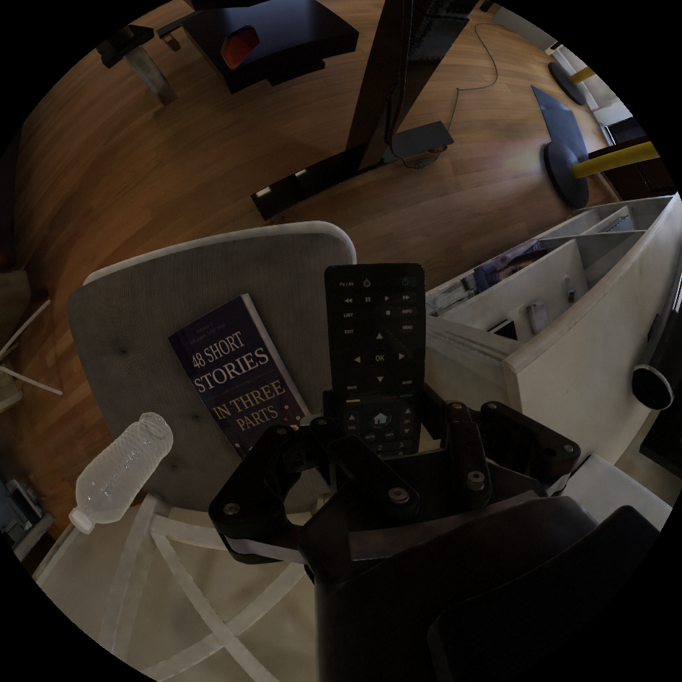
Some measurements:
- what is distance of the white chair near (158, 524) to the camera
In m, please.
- 0.276 m.
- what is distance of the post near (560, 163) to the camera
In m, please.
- 0.689 m.
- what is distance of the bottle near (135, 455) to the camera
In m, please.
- 0.207 m.
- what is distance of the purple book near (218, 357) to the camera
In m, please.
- 0.253 m.
